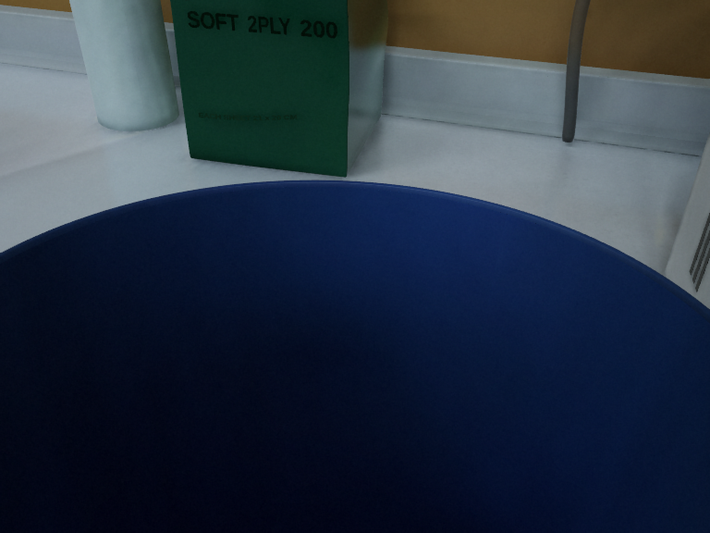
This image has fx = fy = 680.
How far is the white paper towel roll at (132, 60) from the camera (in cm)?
50.2
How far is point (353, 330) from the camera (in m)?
0.114
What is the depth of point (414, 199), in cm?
10.3
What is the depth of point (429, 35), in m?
0.538
